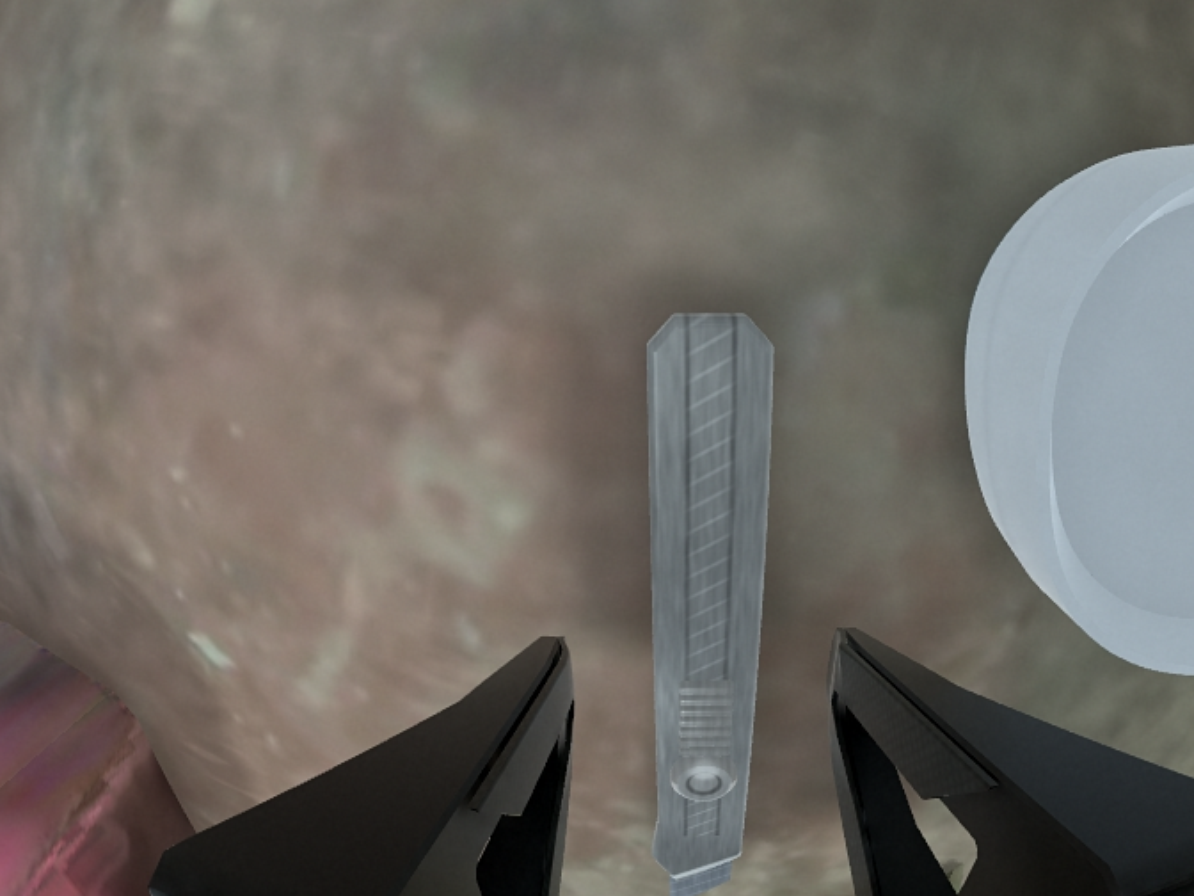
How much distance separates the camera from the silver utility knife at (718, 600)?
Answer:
12 centimetres
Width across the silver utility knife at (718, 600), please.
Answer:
2 centimetres
